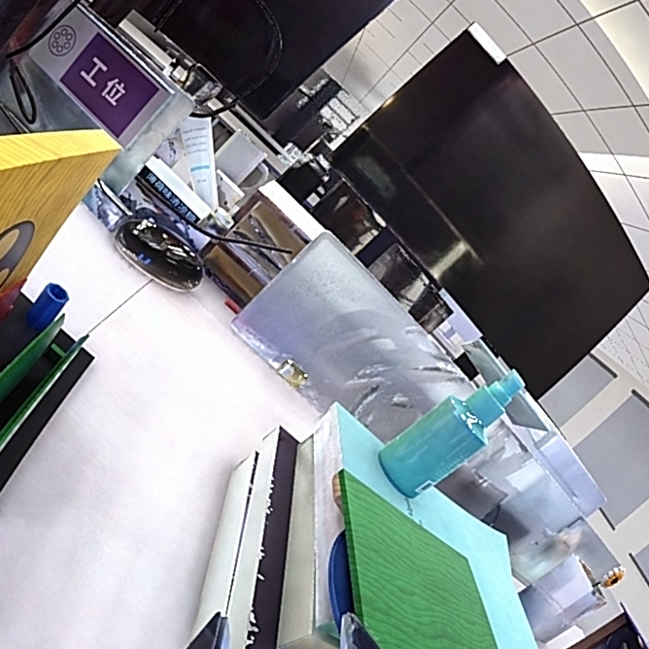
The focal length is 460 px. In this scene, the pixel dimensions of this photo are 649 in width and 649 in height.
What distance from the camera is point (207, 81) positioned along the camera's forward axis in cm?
58.6

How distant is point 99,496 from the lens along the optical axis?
22.7 cm

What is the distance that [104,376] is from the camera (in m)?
0.30

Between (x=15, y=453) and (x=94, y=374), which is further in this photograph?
(x=94, y=374)

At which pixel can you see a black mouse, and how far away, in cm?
(139, 235), 43.8 cm

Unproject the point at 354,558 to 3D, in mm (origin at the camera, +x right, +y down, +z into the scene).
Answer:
(14, 99, 178)

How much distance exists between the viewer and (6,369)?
6.53 inches

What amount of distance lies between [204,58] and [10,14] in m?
0.36

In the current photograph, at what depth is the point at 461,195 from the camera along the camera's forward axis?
0.68 m

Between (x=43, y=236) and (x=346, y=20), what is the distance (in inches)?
24.54

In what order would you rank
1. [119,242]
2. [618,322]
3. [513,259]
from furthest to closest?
[618,322], [513,259], [119,242]

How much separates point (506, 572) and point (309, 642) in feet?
0.91

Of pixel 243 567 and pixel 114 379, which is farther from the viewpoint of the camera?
pixel 114 379

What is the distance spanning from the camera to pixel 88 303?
34.3cm

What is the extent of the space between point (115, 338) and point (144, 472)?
0.12m

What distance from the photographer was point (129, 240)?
43.6 cm

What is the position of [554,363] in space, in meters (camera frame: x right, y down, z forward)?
(0.435, 0.077, 0.793)

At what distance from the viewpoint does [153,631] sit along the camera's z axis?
0.19 metres

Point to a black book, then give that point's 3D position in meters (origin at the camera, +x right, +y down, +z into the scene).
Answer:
[269,516], at (-0.032, 0.117, 0.260)
